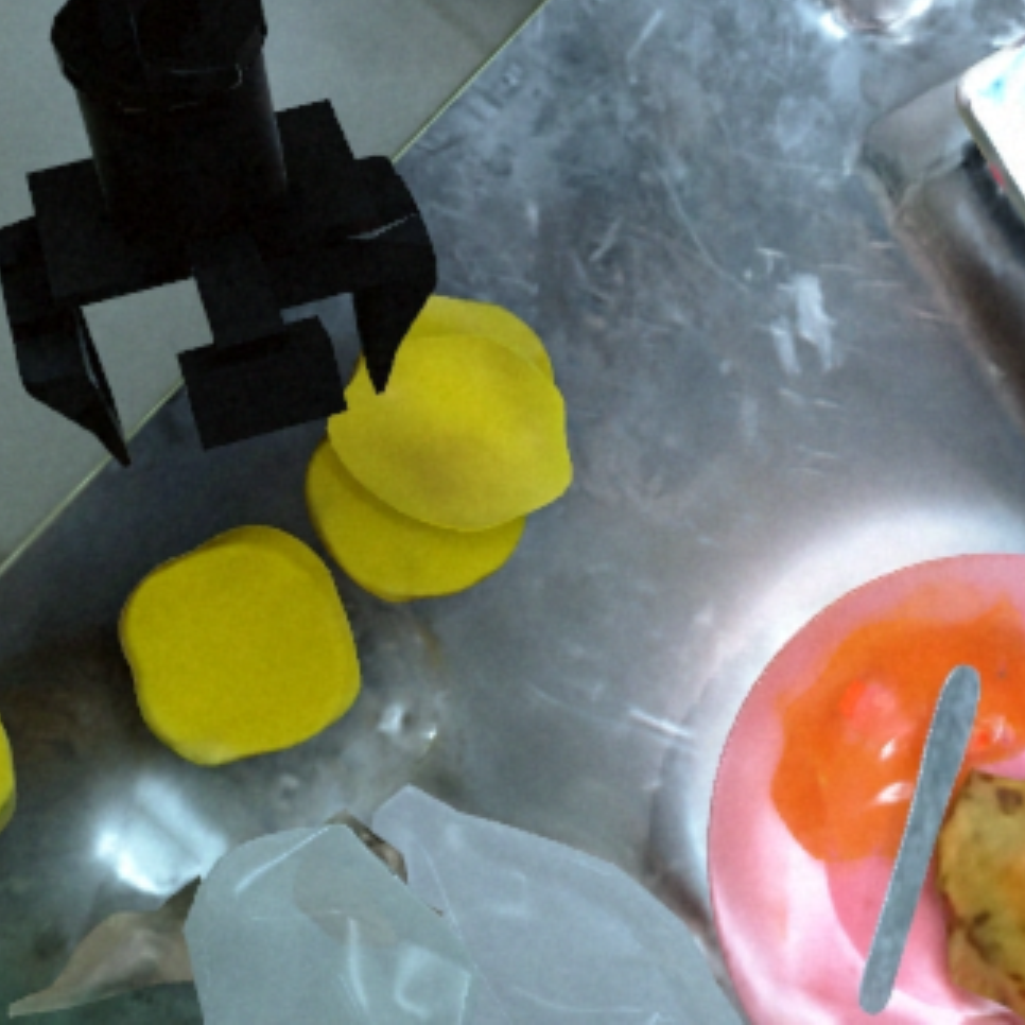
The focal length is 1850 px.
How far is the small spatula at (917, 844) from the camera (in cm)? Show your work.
Actual size ≈ 13.5 cm
Opposite edges: (869, 1015), (969, 665)
Size in pixels = sqrt((969 - 869)^2 + (1015 - 665)^2) = 364 px
Depth = focal length * actual size / size in pixels = 1850 * 13.5 / 364 = 68.6 cm
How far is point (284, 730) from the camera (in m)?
0.67
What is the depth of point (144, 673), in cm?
67.0
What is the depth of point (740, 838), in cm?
66.9
